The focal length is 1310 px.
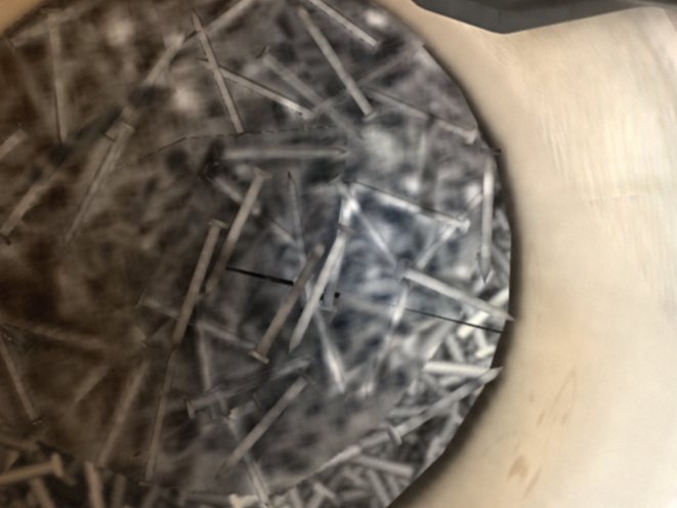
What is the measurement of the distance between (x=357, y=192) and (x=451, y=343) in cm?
2.5

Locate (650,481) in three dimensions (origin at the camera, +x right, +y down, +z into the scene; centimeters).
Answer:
(3.0, 2.2, 13.0)

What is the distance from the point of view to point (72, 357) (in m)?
0.17

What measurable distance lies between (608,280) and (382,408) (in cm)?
4.4

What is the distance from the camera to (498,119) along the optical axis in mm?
181

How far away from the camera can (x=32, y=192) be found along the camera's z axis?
169mm

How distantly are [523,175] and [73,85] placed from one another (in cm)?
6.2

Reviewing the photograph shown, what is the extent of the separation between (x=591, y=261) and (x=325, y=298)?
0.04 m

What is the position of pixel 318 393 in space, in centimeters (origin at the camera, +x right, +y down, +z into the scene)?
(-0.3, 1.9, 18.2)

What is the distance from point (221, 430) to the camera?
17.9 cm

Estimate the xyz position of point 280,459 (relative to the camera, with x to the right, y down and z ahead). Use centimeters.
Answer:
(-0.8, 2.8, 18.1)

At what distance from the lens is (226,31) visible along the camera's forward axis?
176 millimetres

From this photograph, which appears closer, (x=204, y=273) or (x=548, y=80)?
(x=548, y=80)

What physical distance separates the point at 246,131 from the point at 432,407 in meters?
0.05

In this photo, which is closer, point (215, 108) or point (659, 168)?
point (659, 168)

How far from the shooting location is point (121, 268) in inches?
6.85

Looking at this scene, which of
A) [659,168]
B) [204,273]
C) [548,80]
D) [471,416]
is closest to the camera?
[659,168]

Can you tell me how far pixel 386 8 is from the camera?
0.18m

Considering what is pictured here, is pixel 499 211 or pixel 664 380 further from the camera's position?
pixel 499 211

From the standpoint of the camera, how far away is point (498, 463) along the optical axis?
17.4 cm

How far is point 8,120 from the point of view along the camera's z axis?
0.17 metres

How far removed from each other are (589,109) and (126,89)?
0.06m

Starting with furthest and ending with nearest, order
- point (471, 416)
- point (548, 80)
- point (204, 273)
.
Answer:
point (471, 416) > point (204, 273) > point (548, 80)
